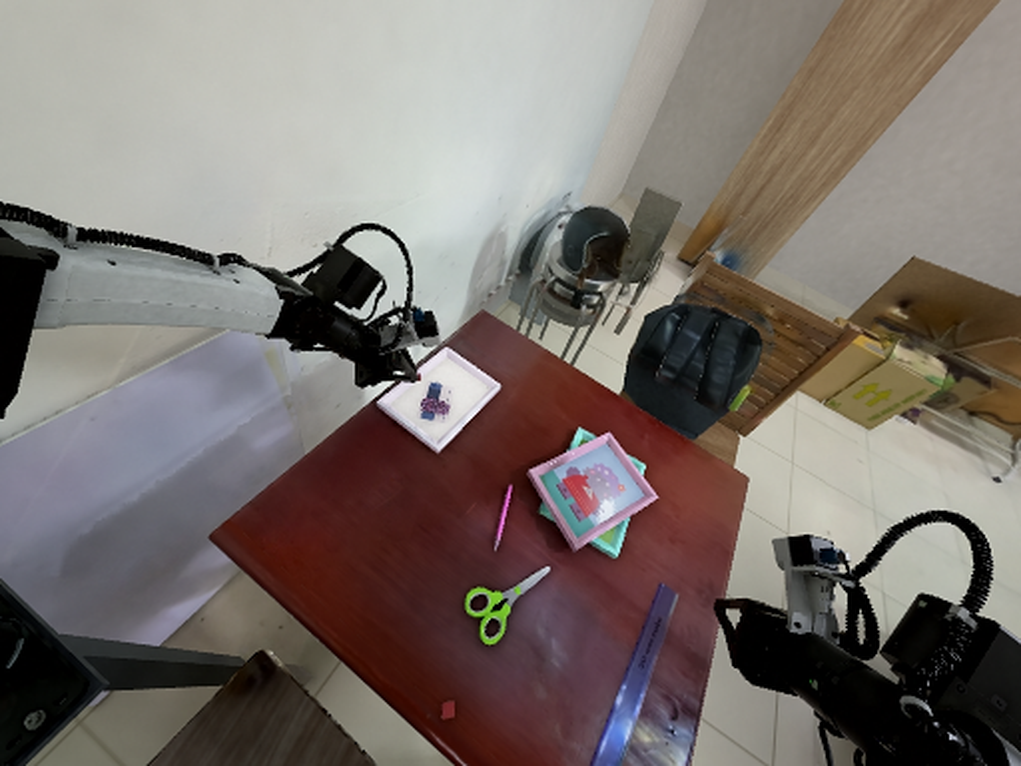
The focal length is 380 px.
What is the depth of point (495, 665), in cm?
48.2
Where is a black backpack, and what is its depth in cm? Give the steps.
Position in the image: (690, 393)
Edges: (634, 342), (747, 393)
Span in pixels = √((747 − 634)² + (393 − 342)²) = 124 px
Actual span ≈ 34.3 cm
Depth = focal length × actual span ÷ span in pixels = 380 × 34.3 ÷ 124 = 105.1 cm
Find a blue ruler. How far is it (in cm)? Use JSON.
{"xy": [625, 717], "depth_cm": 47.7}
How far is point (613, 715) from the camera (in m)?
0.48
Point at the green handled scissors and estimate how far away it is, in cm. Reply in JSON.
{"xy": [537, 577], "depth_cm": 54.8}
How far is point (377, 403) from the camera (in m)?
0.65
